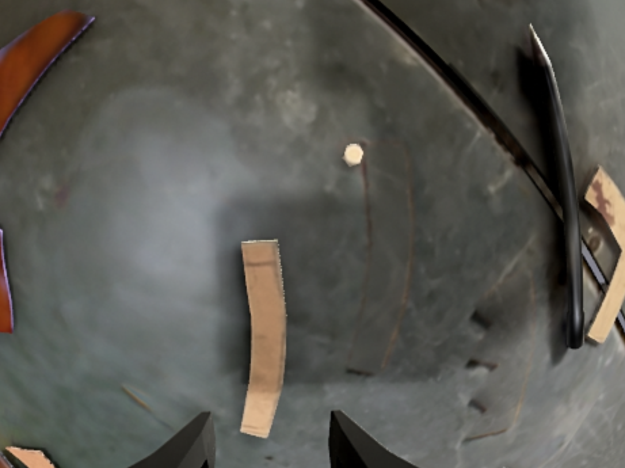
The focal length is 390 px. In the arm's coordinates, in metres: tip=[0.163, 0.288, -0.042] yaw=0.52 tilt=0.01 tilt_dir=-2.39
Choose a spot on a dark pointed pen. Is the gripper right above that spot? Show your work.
Dark pointed pen: pixel (553, 113)
Where the gripper would land: (272, 360)
Gap right in the picture ≈ 0.104 m
Gap up in the picture ≈ 0.099 m
Picture right, in the arm's axes = (cos(yaw), sin(yaw)) = (cos(0.52), sin(0.52)) = (0.868, 0.497)
Picture up, in the arm's axes = (-sin(yaw), cos(yaw)) = (-0.497, 0.868)
Move = gap right × picture right + gap up × picture up = 0.104 × (0.868, 0.497) + 0.099 × (-0.497, 0.868) = (0.041, 0.138) m
New position = tip + move = (0.163, 0.288) + (0.041, 0.138) = (0.204, 0.426) m
Distance to move = √(0.041² + 0.138²) = 0.144 m
Lined up (within 0.02 m)? 0.144 ≥ 0.02, so no
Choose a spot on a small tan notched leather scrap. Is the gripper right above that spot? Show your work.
Small tan notched leather scrap: pixel (31, 457)
Where the gripper would land: (272, 360)
Gap right in the picture ≈ -0.134 m
Gap up in the picture ≈ -0.072 m
Picture right, in the arm's axes = (cos(yaw), sin(yaw)) = (cos(0.52), sin(0.52)) = (0.868, 0.497)
Picture up, in the arm's axes = (-sin(yaw), cos(yaw)) = (-0.497, 0.868)
Move = gap right × picture right + gap up × picture up = -0.134 × (0.868, 0.497) + (-0.072) × (-0.497, 0.868) = (-0.081, -0.129) m
New position = tip + move = (0.163, 0.288) + (-0.081, -0.129) = (0.082, 0.159) m
Distance to move = √((-0.081)² + (-0.129)²) = 0.152 m
Lined up (within 0.02 m)? 0.152 ≥ 0.02, so no
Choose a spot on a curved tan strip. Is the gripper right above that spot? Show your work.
Curved tan strip: pixel (258, 403)
Where the gripper would land: (272, 360)
Gap right in the picture ≈ -0.006 m
Gap up in the picture ≈ -0.021 m
Picture right, in the arm's axes = (cos(yaw), sin(yaw)) = (cos(0.52), sin(0.52)) = (0.868, 0.497)
Picture up, in the arm's axes = (-sin(yaw), cos(yaw)) = (-0.497, 0.868)
Move = gap right × picture right + gap up × picture up = -0.006 × (0.868, 0.497) + (-0.021) × (-0.497, 0.868) = (0.005, -0.021) m
New position = tip + move = (0.163, 0.288) + (0.005, -0.021) = (0.168, 0.267) m
Distance to move = √(0.005² + (-0.021)²) = 0.022 m
Lined up (within 0.02 m)? 0.022 ≥ 0.02, so no
